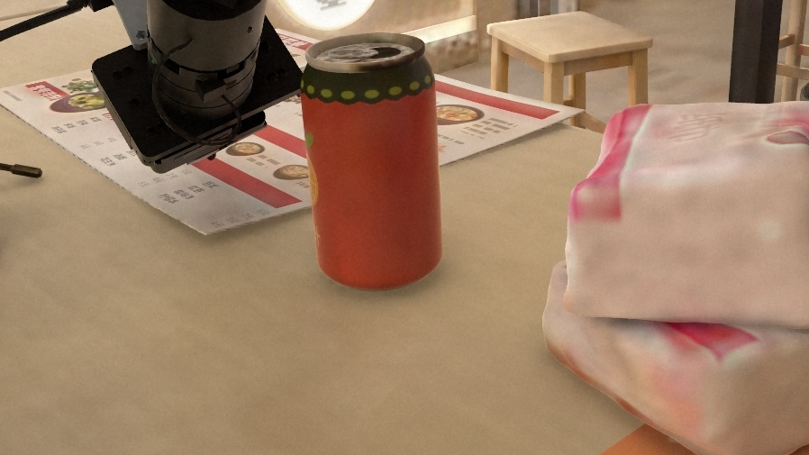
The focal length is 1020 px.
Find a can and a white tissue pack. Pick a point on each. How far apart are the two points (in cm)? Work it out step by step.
Can: pixel (372, 194), depth ≈ 46.7 cm
White tissue pack: pixel (645, 228), depth ≈ 34.8 cm
Gap in the image plane ≈ 9.6 cm
Depth gap = 46.7 − 34.8 = 11.9 cm
Straight-line distance = √(gap in the image plane² + depth gap²) = √(9.6² + 11.9²) = 15.3 cm
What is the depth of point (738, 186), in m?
0.332
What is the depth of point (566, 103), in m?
2.428
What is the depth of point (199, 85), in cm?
50.8
